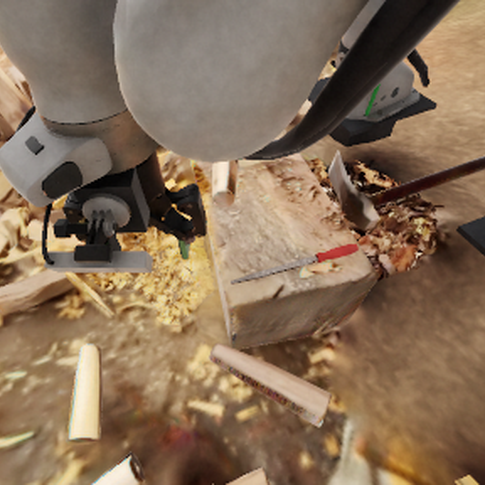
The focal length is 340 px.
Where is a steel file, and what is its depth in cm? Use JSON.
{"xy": [339, 253], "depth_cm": 50.3}
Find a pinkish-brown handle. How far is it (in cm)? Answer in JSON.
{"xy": [250, 373], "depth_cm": 54.5}
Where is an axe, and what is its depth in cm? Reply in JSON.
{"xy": [354, 209], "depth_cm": 66.9}
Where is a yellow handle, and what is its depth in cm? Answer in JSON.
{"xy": [90, 421], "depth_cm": 52.0}
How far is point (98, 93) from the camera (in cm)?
22.4
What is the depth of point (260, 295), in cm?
49.0
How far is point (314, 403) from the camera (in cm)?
50.0
